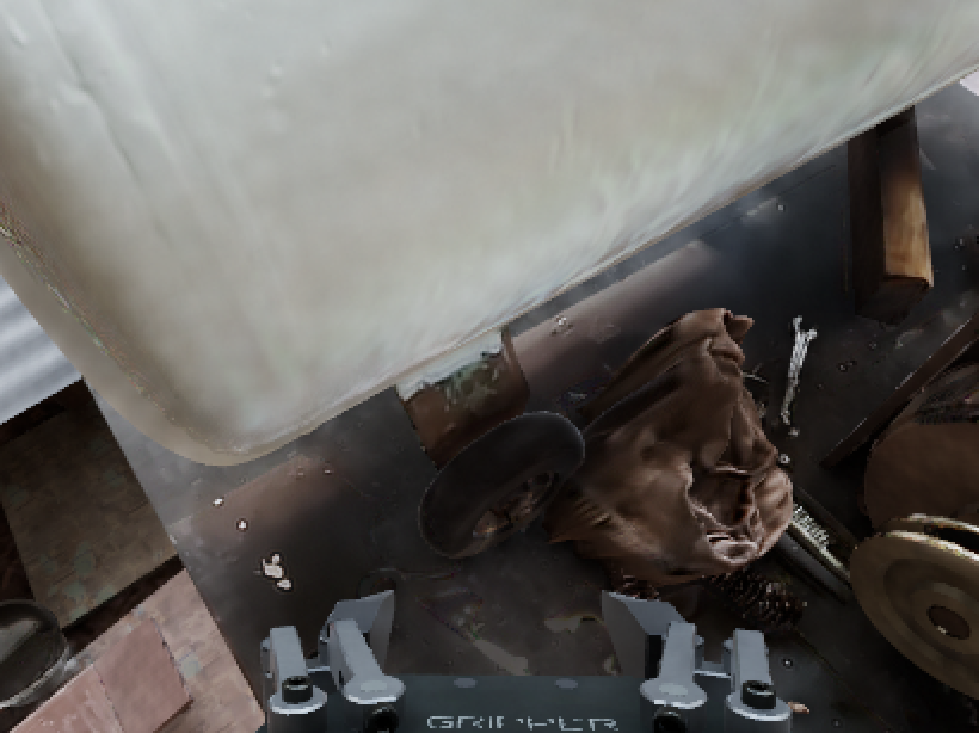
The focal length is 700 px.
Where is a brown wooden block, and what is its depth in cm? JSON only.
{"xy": [872, 161], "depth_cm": 54.1}
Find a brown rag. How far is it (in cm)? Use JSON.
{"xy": [688, 445], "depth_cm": 38.6}
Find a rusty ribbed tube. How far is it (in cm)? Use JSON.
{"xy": [786, 605], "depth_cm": 41.3}
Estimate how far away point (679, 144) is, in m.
0.28
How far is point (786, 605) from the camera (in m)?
0.41
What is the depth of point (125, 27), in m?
0.18
